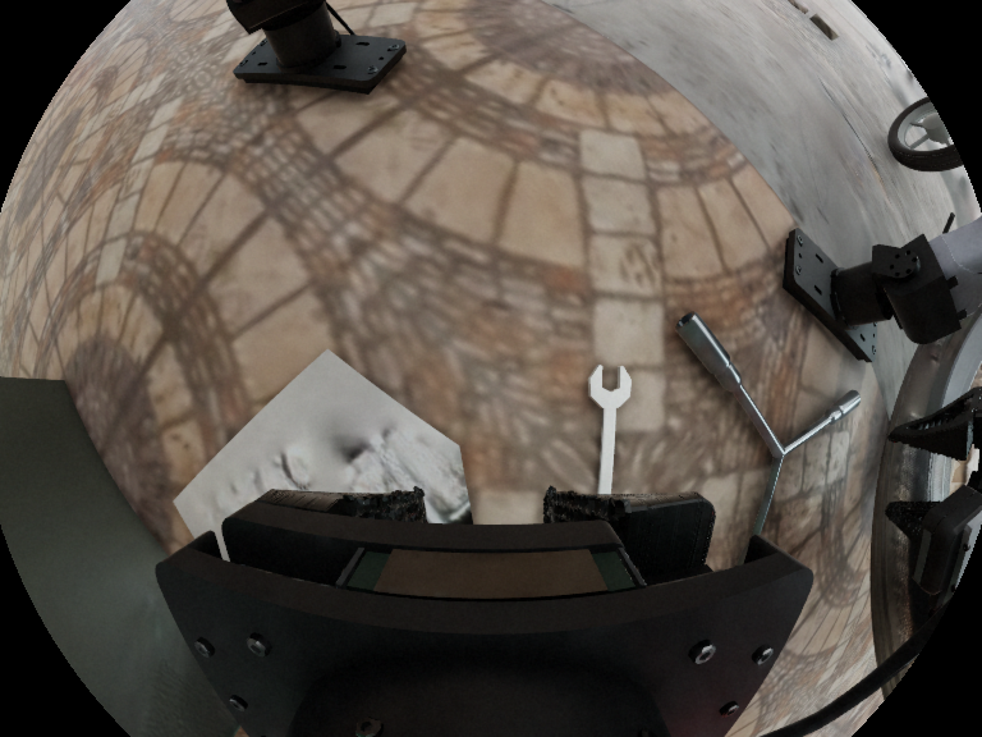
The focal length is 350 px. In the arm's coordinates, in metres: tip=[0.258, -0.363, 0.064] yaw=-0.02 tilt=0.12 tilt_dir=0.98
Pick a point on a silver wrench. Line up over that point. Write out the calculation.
Silver wrench: at (609, 402)
Going straight down, the gripper lands at: (477, 458)
Offset right in the image ≈ 0.090 m
Offset up in the image ≈ 0.037 m
Image right, in the arm's axes = (cos(yaw), sin(yaw)) = (cos(-0.02), sin(-0.02)) = (1.000, -0.020)
Image up, in the arm's axes = (-sin(yaw), cos(yaw)) = (0.020, 1.000)
Move = offset right × image right + offset up × image up = 0.090 × (1.000, -0.020) + 0.037 × (0.020, 1.000) = (0.091, 0.035) m
Goal = tip + move = (0.258, -0.363) + (0.091, 0.035) = (0.349, -0.328) m
Length of the move = √(0.091² + 0.035²) = 0.097 m
Lined up before the move (within 0.02 m)? 0.097 ≥ 0.02, so no
